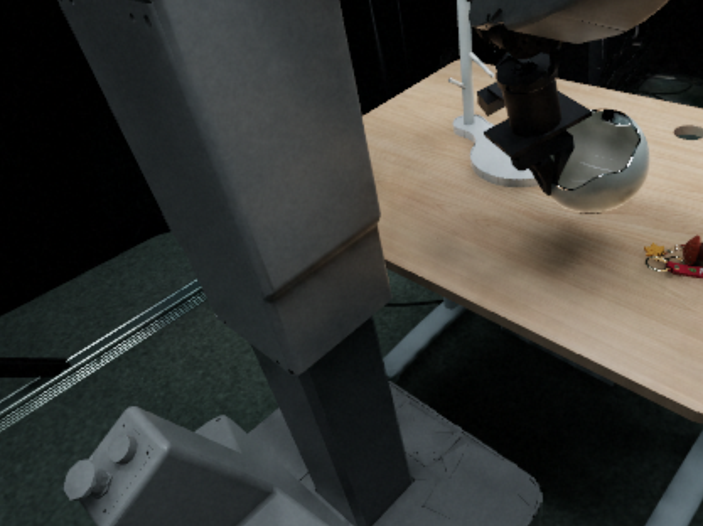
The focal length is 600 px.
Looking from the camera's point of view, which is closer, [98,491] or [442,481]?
[98,491]

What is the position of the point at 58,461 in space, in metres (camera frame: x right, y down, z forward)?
(-0.693, 0.477, 1.492)

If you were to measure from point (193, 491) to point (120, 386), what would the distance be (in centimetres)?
107.4

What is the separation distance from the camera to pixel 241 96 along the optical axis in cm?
47.3

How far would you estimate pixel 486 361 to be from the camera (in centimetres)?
146.4

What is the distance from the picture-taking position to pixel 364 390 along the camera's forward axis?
786 mm

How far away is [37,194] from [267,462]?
1398 mm

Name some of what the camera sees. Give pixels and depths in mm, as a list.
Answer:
- white stand (486, 150): 978 mm
- red strap keychain (698, 252): 682 mm

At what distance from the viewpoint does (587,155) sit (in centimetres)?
77.7

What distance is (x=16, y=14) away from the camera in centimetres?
171.3

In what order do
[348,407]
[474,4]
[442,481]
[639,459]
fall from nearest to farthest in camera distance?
[474,4] < [348,407] < [442,481] < [639,459]

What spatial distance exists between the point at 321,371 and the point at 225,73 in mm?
373

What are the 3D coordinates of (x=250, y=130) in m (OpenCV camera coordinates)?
(-0.078, -0.103, 0.489)

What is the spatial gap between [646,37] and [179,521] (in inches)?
95.19

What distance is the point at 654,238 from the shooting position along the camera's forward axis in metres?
0.76

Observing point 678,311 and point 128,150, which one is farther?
point 128,150

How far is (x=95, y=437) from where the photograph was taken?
152.6cm

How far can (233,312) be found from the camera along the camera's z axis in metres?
0.68
